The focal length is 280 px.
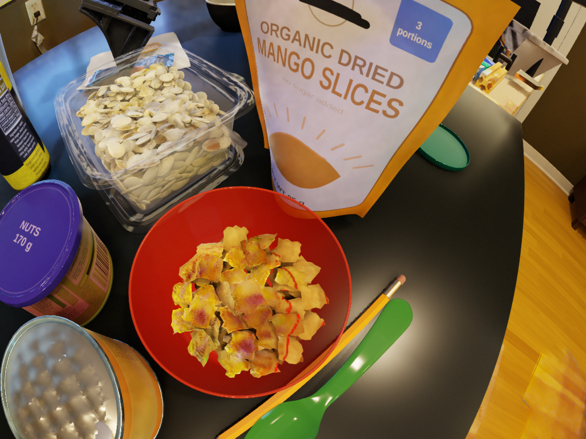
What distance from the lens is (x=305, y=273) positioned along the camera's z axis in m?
0.170

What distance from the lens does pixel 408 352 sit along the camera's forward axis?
17.1 centimetres

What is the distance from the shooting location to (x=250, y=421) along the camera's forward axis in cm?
13.1

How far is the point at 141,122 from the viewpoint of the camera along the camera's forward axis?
0.622 ft

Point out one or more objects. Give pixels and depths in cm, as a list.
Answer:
- green spoon (281,422): 13.7 cm
- tin can (136,396): 10.2 cm

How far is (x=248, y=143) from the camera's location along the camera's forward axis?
0.259m

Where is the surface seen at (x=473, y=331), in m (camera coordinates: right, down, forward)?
(0.148, 0.092, 0.181)

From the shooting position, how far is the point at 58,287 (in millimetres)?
114

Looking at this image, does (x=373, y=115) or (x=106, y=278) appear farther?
(x=106, y=278)

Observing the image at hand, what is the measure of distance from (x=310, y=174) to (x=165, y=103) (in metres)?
0.159

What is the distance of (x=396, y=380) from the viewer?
15.9 cm

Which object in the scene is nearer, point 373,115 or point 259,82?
point 373,115

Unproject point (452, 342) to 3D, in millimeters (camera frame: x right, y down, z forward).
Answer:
(124, 95, 176)

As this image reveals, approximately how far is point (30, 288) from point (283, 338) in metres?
0.149

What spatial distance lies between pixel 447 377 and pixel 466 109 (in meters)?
0.410

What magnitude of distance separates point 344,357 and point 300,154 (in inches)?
5.24

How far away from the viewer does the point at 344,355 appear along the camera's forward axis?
6.56 inches

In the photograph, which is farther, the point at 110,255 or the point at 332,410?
the point at 110,255
